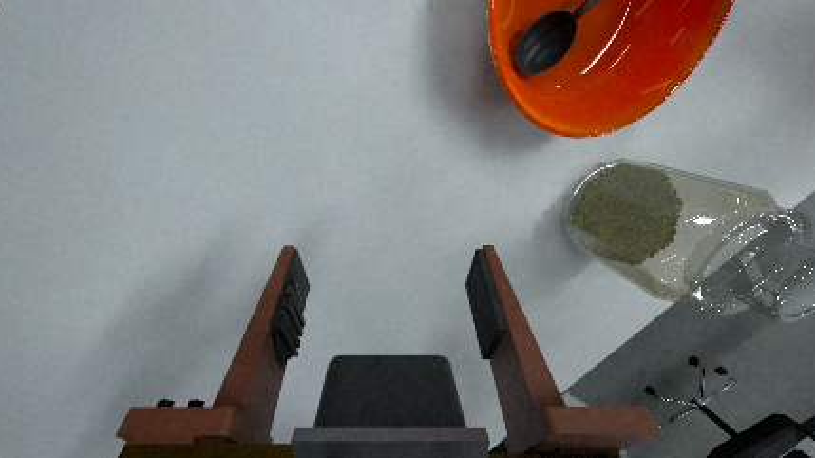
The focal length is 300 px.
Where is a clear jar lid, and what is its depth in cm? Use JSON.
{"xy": [722, 286], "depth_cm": 23.9}
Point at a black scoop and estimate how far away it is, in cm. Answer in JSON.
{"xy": [551, 25], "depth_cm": 25.2}
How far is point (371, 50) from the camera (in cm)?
25.5
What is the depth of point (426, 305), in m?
0.387
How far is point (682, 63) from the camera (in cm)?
24.9
